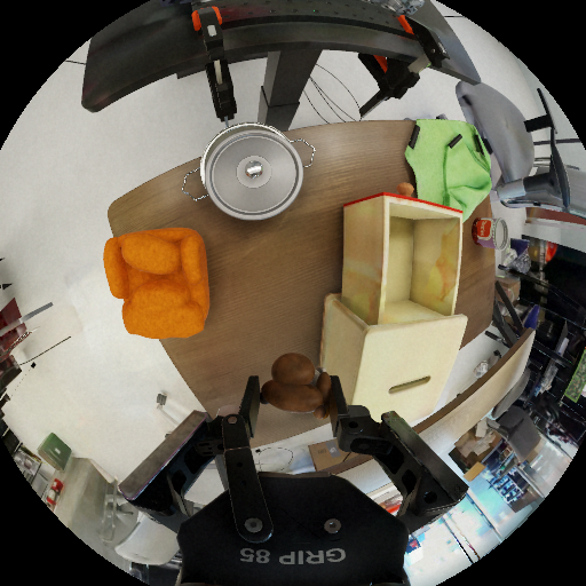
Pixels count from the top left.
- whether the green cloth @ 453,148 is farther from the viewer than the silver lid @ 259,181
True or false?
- true
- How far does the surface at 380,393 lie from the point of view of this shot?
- about 20.4 centimetres
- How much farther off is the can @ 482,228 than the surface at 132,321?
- about 10.0 centimetres
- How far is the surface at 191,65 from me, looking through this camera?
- about 12.8 centimetres
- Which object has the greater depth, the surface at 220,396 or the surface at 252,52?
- the surface at 220,396
